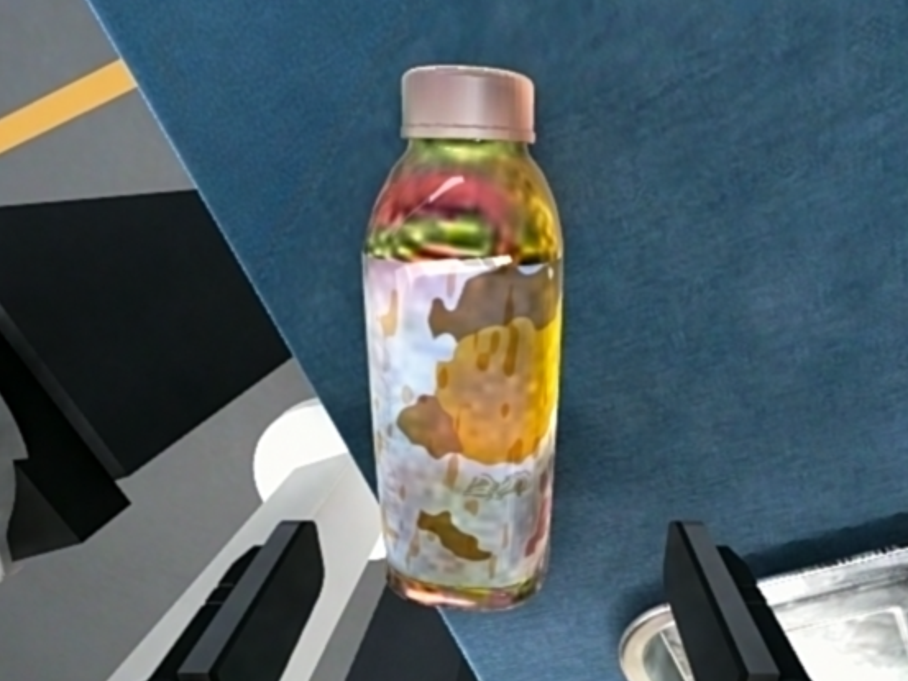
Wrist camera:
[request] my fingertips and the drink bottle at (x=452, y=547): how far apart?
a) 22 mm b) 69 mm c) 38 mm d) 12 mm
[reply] c
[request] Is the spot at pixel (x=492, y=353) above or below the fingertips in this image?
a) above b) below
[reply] a
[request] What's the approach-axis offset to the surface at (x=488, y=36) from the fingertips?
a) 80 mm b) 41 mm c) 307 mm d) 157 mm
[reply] a
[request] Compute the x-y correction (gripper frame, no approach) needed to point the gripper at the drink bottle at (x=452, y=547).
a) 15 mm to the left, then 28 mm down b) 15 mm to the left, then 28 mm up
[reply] a
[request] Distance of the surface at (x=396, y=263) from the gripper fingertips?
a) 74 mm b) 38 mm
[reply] a
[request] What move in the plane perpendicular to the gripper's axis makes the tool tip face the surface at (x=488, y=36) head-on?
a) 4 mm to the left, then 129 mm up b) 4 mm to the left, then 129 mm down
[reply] a
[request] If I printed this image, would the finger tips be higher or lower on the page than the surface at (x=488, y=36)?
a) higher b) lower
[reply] b
